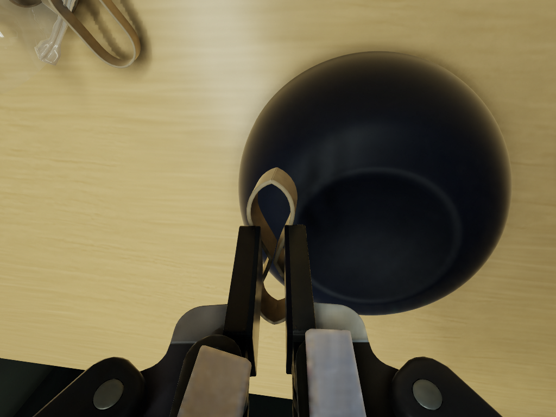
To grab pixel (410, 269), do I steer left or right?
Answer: right
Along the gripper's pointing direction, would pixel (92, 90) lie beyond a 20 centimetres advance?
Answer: no
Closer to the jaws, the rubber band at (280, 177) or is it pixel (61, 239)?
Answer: the rubber band at (280, 177)
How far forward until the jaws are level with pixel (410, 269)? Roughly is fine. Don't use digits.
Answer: three centimetres
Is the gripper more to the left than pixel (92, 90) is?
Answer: no
